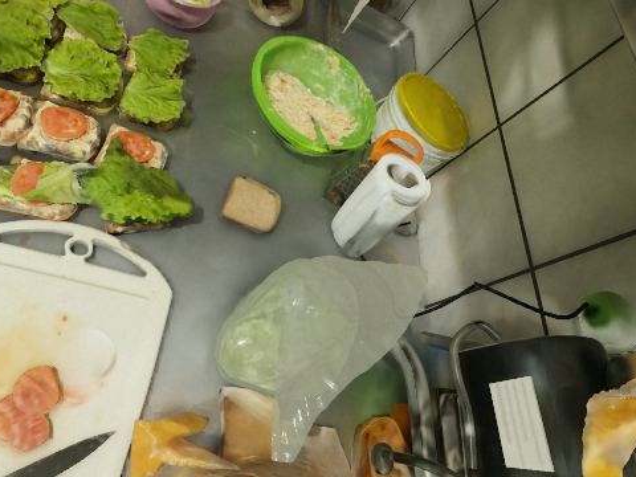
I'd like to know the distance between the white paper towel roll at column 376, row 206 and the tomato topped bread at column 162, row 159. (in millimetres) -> 363mm
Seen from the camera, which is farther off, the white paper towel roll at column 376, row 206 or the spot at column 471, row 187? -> The spot at column 471, row 187
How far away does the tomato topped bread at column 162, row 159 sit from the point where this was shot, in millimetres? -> 679mm
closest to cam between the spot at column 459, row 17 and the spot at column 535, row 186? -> The spot at column 535, row 186
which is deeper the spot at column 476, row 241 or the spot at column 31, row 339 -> The spot at column 476, row 241
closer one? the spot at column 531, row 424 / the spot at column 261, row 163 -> The spot at column 531, row 424
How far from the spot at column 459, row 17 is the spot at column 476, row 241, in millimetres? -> 571mm
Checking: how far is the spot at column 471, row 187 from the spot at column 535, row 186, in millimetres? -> 147mm
